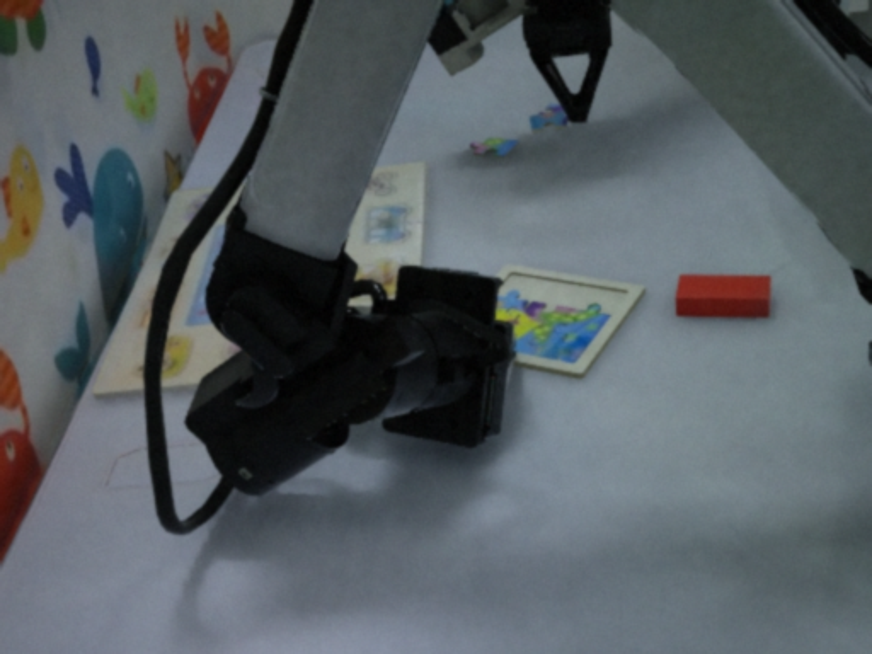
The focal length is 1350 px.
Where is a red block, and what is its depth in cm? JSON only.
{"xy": [709, 302], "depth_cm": 88.6}
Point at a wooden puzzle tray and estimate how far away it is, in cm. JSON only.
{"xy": [528, 283], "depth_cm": 95.5}
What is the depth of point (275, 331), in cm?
65.9
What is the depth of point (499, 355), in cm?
73.5
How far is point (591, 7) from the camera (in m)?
1.03
